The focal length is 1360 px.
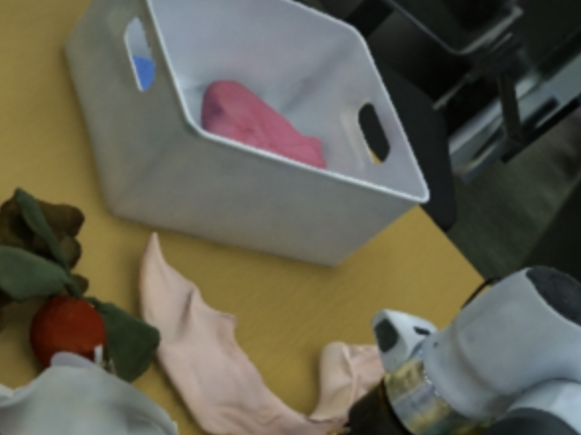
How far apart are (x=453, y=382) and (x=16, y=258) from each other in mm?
396

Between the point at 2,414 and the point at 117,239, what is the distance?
375mm

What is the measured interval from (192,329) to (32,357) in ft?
0.609

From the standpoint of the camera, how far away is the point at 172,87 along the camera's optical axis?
1386mm

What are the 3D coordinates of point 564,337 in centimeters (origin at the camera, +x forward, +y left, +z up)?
(108.5, -21.6, -9.5)

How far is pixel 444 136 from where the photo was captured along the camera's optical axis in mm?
3001

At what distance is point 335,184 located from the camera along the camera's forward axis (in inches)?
59.27

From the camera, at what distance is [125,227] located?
4.759 feet

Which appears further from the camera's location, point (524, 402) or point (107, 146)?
point (107, 146)

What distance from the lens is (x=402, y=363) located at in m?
1.170

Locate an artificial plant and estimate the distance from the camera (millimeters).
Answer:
[83, 323], 1208 millimeters

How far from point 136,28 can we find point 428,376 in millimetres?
650

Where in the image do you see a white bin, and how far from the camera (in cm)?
(329, 71), 176.1 cm

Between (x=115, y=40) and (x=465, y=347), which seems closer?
(x=465, y=347)

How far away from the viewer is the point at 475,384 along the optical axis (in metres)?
1.123

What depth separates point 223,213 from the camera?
1.493 meters

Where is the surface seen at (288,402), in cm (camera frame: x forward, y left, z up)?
(146.2, 0.2, -20.0)

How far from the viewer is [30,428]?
3.538 feet
